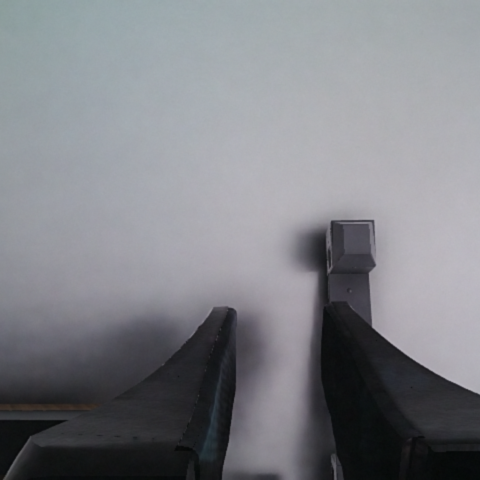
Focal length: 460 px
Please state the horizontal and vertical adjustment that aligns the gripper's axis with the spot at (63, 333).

In the gripper's own frame, pointing the fingers straight at the spot at (63, 333) calls for a shift of 74 mm to the left and 18 mm down.

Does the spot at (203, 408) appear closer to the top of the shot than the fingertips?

No.

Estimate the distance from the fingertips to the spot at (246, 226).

The spot at (246, 226) is located 48 mm from the end effector's fingertips.

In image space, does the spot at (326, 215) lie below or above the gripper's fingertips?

The spot at (326, 215) appears above the gripper's fingertips in the frame.

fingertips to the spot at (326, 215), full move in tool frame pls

The TCP reaches the spot at (326, 215) after a tool-frame translation of 18 mm to the right, 20 mm up and 45 mm forward.

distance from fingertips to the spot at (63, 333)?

Distance from the claw tips to the spot at (63, 333) is estimated at 82 mm.

